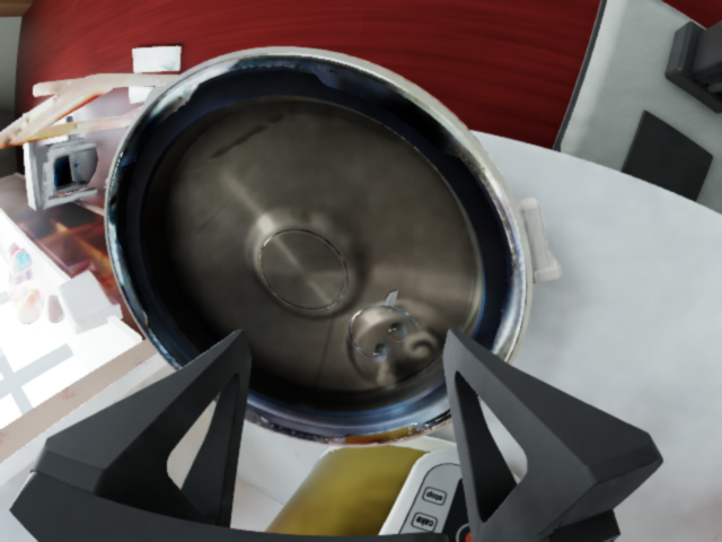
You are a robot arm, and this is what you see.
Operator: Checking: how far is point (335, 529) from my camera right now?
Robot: 202 millimetres
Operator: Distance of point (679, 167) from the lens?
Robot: 500 millimetres
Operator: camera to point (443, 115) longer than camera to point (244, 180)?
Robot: No
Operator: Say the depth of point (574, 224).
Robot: 190 millimetres
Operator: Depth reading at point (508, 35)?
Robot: 722 millimetres
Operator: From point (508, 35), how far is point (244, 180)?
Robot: 895 millimetres
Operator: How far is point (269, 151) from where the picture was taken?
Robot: 181 millimetres
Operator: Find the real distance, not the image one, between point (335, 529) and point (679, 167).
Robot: 845 millimetres
